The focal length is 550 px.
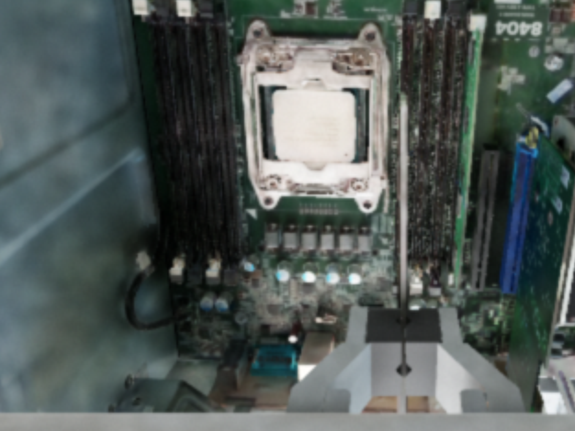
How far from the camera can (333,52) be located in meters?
0.263

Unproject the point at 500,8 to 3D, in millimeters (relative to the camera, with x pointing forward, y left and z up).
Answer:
(240, -105, 102)

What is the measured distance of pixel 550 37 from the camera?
0.791ft

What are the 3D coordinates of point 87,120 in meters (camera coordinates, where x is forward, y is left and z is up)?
(0.262, 0.085, 0.045)

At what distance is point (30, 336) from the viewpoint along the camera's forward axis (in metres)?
0.243

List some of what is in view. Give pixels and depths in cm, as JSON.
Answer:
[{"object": "cpu", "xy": [333, 129], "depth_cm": 28.0}, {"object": "ram module", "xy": [405, 142], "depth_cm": 13.4}]

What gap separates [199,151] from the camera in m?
0.310

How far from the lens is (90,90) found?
262 mm

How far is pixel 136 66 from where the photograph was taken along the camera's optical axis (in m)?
0.295

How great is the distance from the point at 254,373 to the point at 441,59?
0.731 ft

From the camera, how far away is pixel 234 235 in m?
0.326

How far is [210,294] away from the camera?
35.3 cm
